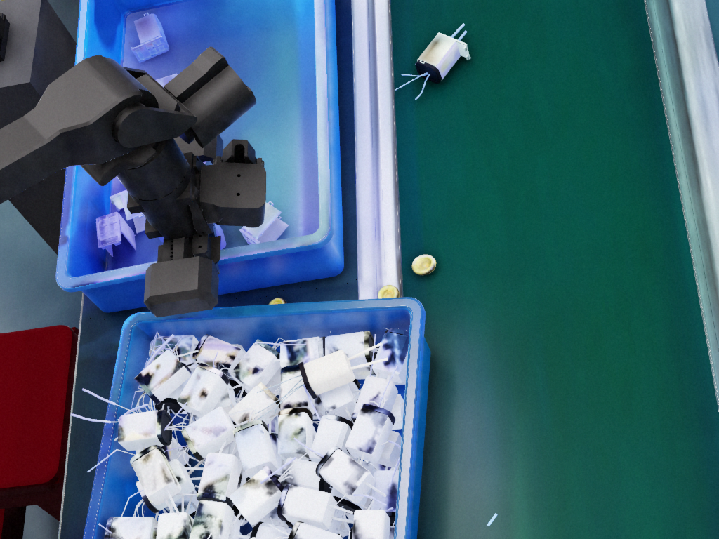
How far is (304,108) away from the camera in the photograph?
1.38 metres

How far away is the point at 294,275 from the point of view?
1.26 meters

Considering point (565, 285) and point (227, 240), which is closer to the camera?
point (565, 285)

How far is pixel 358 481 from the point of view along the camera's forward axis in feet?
3.53

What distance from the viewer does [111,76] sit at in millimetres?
1003

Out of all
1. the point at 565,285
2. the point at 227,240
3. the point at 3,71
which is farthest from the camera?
the point at 3,71

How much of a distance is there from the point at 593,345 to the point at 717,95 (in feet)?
0.96

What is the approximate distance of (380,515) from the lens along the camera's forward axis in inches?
41.62

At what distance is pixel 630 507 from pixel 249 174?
434 millimetres

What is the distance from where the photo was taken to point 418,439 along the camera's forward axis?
1.14 m

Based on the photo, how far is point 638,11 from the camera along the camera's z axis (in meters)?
1.35

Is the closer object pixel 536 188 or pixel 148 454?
pixel 148 454

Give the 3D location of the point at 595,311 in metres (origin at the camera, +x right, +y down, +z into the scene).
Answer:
(0.217, 0.038, 1.188)

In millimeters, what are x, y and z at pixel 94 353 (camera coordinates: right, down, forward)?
(-267, 84, 1297)

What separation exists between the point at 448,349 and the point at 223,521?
267mm

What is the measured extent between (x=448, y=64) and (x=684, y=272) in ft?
1.14

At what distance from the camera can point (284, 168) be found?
135.0 centimetres
